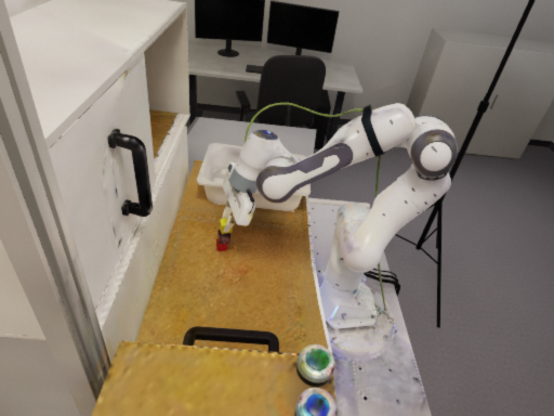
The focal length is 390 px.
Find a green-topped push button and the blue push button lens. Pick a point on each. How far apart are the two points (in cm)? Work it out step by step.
Green-topped push button: at (312, 376), depth ≈ 72.3 cm
Blue push button lens: at (321, 408), depth ≈ 67.2 cm
Gap in the image plane ≈ 3.6 cm
Depth gap = 72.3 - 67.2 = 5.1 cm
Distance = √(gap in the image plane² + depth gap²) = √(3.6² + 5.1²) = 6.2 cm
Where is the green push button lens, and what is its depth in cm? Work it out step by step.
Location: (318, 356)
Opposite edges: (306, 359), (328, 359)
Size in the image = 328 - 306 = 22 px
Real size ≈ 4.2 cm
Depth = focal length · real size / size in the image = 390 · 4.2 / 22 = 74.5 cm
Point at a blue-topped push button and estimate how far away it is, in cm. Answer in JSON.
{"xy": [302, 398], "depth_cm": 68.6}
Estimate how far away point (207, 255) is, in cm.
126.5
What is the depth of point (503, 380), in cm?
216.1
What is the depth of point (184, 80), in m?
1.429
